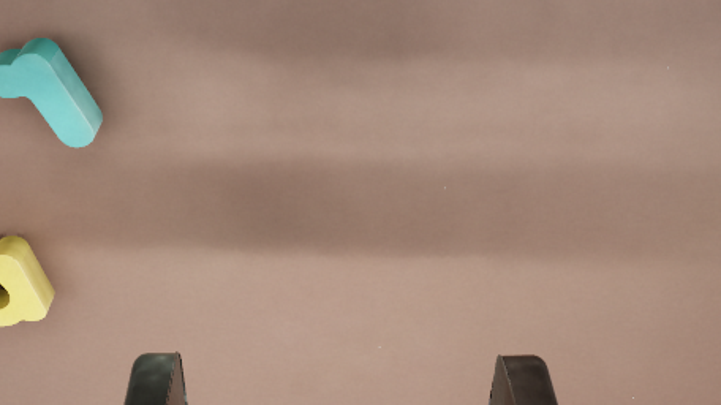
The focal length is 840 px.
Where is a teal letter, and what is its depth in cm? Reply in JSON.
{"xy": [71, 111], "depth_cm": 19.2}
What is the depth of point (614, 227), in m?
0.214
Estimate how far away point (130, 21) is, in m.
0.188
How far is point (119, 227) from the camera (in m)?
0.221
